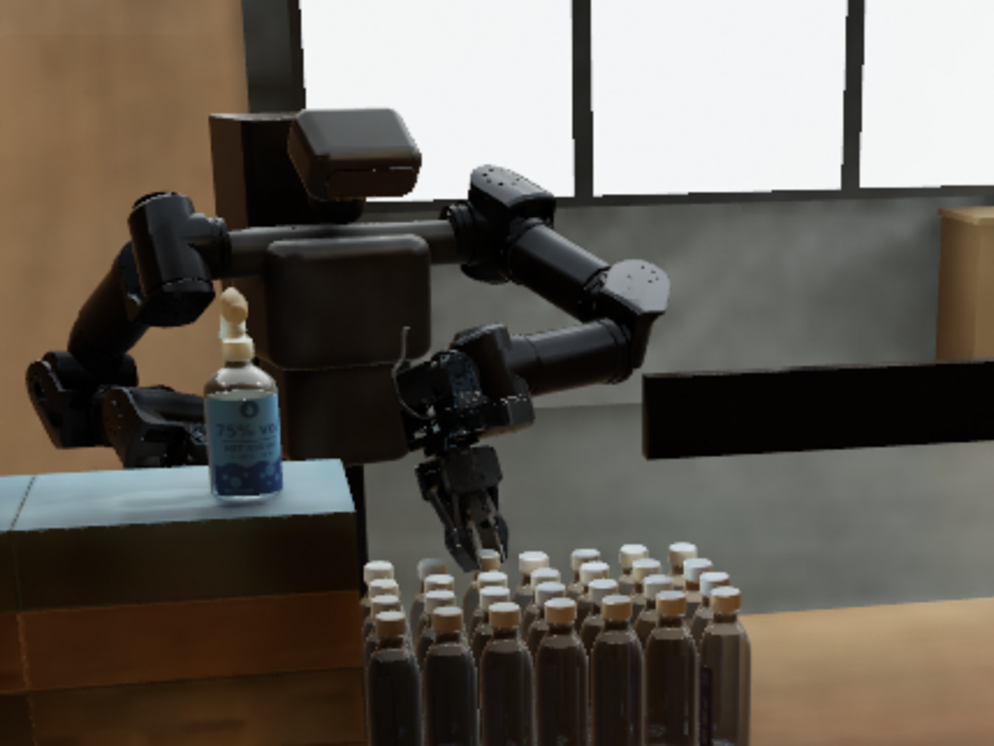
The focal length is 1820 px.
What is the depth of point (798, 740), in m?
2.08
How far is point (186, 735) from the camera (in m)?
1.83
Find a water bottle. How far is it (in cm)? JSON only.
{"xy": [617, 707], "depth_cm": 191.7}
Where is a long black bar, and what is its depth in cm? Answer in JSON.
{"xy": [904, 418], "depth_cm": 186.7}
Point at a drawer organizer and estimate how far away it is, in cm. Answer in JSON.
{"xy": [186, 673], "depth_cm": 180.8}
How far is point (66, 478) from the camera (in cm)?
193.7
